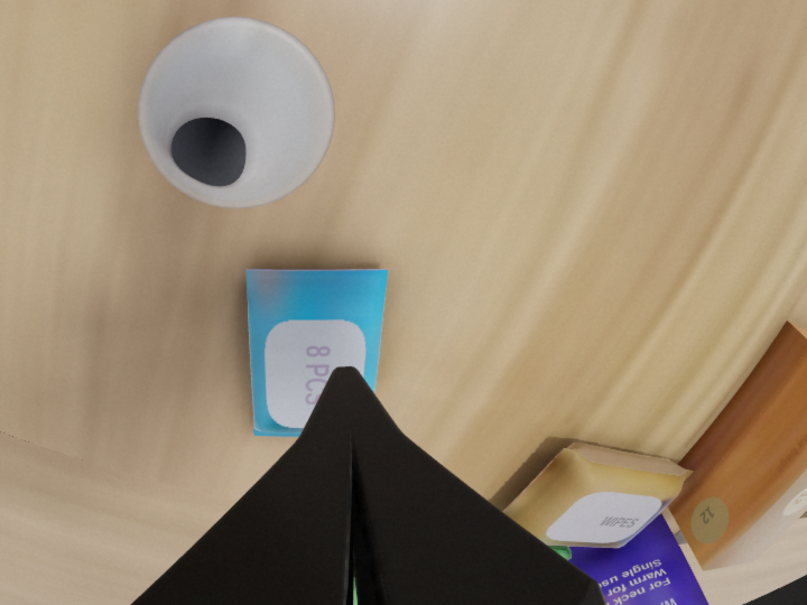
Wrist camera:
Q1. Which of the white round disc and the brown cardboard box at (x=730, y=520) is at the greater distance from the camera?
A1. the brown cardboard box

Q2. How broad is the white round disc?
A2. 68 mm

